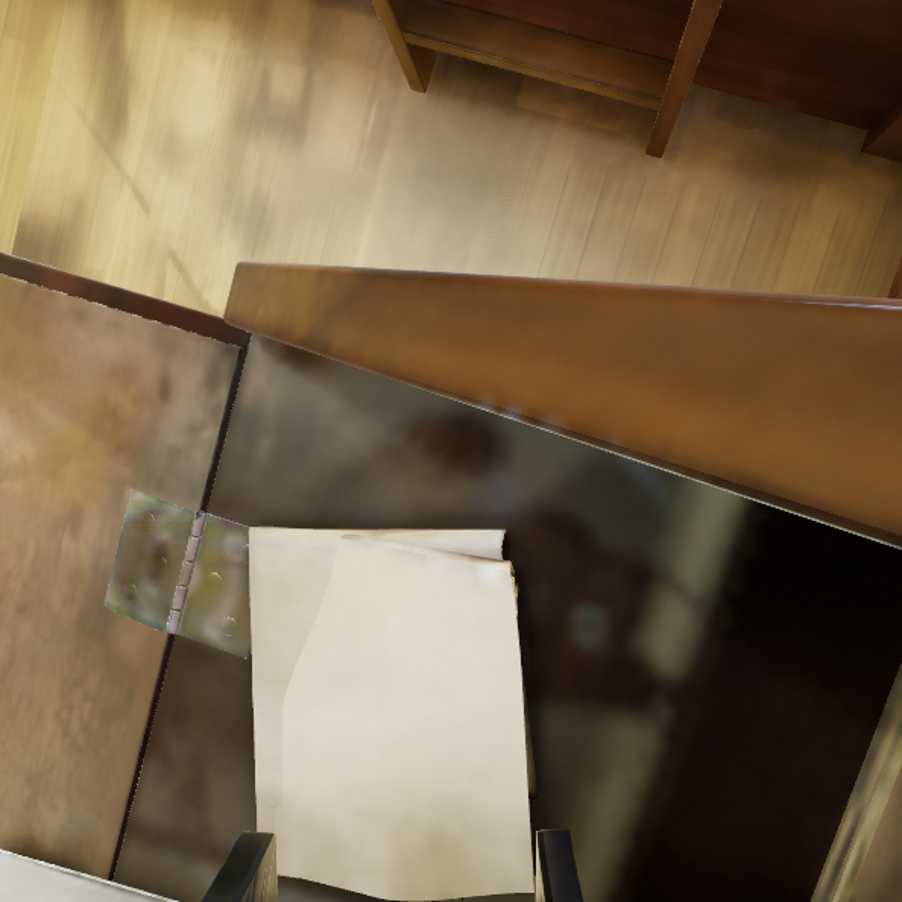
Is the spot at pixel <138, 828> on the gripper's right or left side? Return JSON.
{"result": "left"}
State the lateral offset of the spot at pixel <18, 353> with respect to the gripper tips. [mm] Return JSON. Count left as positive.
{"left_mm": 151}
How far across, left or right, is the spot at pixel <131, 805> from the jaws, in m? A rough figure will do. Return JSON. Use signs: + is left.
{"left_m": 0.11}
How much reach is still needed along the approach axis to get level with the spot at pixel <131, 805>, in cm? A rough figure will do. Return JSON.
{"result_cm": 8}
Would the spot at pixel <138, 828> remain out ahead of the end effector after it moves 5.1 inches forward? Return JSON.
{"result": false}
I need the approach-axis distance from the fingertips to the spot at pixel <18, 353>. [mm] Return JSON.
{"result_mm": 98}
